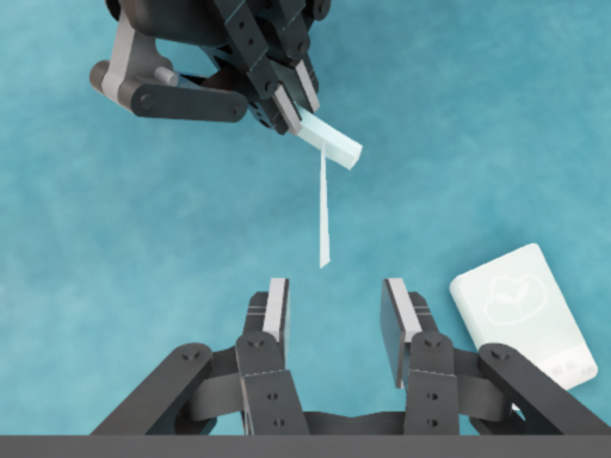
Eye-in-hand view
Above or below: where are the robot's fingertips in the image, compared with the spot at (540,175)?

below

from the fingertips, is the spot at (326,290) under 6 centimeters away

no

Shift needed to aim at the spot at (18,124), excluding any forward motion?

left 19.6 centimeters, then up 2.9 centimeters

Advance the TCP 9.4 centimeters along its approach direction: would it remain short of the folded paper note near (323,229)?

no

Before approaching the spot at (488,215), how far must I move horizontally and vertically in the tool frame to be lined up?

right 10.3 centimeters, then down 2.0 centimeters

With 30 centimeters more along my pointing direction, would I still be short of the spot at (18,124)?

no

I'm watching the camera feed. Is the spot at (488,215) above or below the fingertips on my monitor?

above

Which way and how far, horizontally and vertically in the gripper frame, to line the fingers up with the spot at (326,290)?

right 0.1 centimeters, then down 5.8 centimeters

